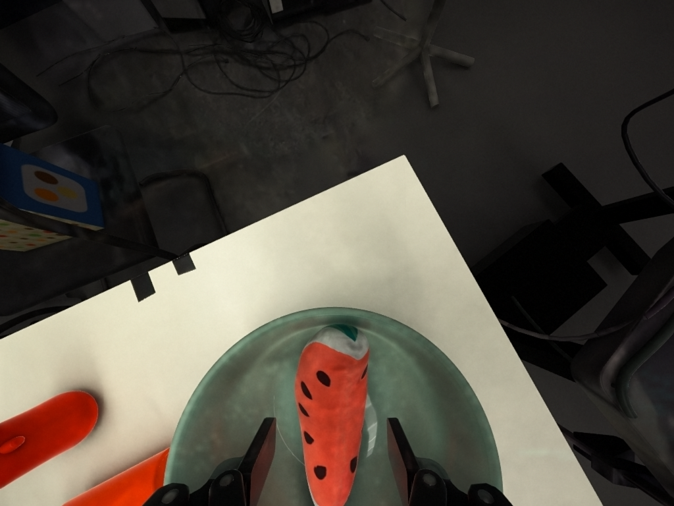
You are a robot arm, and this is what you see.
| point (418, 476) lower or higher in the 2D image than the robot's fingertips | lower |
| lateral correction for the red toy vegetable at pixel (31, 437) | left: 213 mm |
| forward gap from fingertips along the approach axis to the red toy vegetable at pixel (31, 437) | 15 mm |
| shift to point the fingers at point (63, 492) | left: 231 mm and down: 88 mm |
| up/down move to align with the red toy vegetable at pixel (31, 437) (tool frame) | down: 18 mm |
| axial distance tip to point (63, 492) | 55 mm |
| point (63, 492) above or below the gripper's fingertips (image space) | below |
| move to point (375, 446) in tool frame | right: 35 mm, down: 40 mm and forward: 38 mm |
